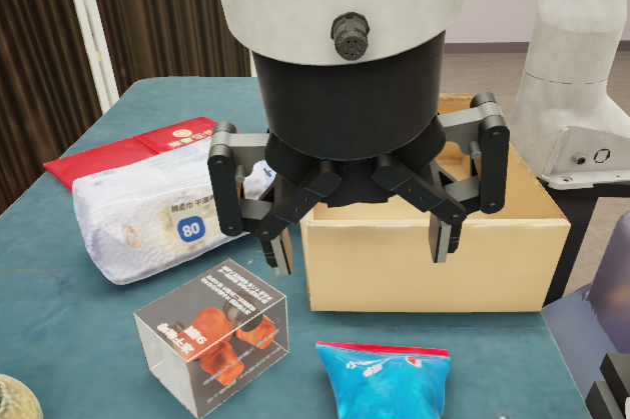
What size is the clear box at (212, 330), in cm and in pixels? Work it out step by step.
Physical size ≈ 13.8 cm
Edge pixels: (154, 375), (271, 286)
Size in pixels = sqrt((271 - 154)^2 + (375 - 286)^2) = 147 px
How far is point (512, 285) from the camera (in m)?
0.519
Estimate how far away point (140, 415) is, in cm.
44.5
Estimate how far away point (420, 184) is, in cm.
23.8
